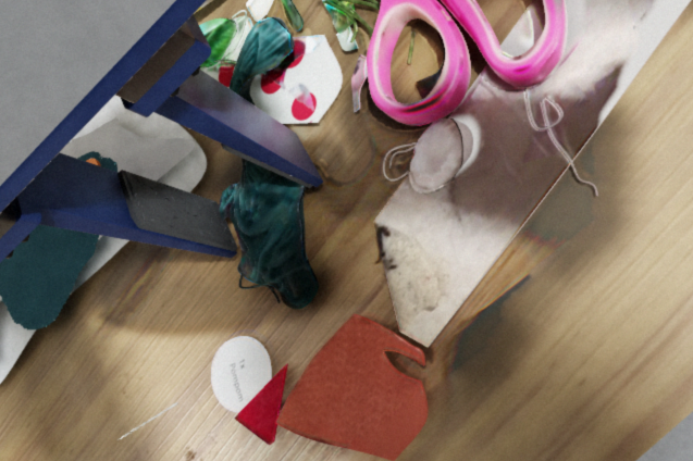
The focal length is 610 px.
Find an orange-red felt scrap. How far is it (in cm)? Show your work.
Location: (357, 382)
Opposite edges: (337, 446), (397, 335)
Size in the image = √((397 − 337)² + (446 − 335)²) = 126 px
Physical size ≈ 4.5 cm
Depth = focal length × physical size / size in the image = 610 × 4.5 / 126 = 21.8 cm
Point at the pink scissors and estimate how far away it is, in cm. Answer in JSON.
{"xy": [395, 11], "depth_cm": 22.7}
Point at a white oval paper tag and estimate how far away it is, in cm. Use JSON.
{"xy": [239, 378], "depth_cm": 24.2}
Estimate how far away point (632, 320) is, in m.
0.180
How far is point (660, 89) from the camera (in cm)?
18.8
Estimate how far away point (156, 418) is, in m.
0.262
